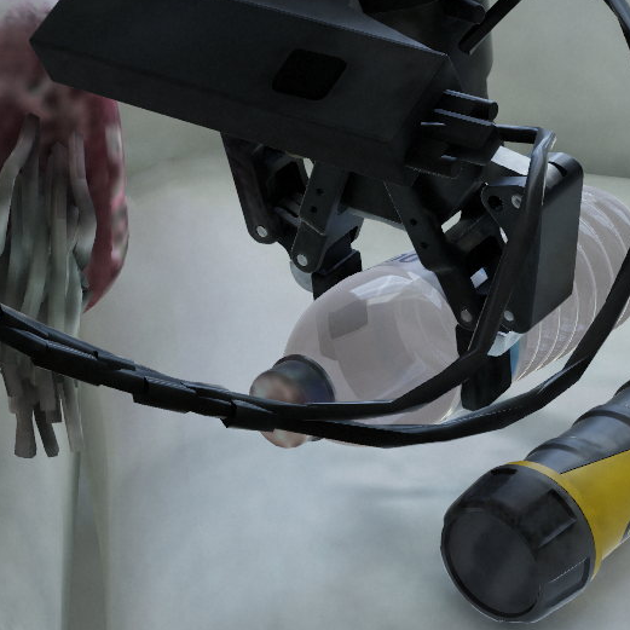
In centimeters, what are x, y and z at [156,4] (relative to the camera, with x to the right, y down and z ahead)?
(-4.9, -9.5, 70.5)

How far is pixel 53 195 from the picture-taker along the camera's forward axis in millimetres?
804

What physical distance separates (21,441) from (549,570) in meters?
0.204

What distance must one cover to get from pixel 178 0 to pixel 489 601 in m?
0.236

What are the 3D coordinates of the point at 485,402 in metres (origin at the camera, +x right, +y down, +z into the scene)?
(0.060, 0.031, 0.816)

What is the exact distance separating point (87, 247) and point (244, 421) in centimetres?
29.6

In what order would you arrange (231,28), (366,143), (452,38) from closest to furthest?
(366,143) → (231,28) → (452,38)

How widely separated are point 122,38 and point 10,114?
0.122 m

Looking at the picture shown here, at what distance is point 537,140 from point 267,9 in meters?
0.106

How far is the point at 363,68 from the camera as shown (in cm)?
65.9

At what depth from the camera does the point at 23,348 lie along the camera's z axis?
509mm

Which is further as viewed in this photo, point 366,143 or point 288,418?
point 366,143

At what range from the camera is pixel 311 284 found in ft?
2.762

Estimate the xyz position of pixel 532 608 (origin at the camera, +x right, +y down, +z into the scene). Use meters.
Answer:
(0.073, 0.099, 0.775)

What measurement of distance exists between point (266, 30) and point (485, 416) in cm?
15.8

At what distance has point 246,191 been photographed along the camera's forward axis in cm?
83.0

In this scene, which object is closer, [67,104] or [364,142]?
[364,142]

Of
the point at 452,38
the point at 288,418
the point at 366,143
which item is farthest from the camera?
the point at 452,38

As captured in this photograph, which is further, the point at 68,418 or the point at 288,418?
the point at 68,418

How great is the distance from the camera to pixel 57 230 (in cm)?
80.0

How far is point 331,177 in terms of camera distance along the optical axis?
0.790 metres

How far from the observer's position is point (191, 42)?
2.262 feet

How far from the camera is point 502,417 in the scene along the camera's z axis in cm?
58.6
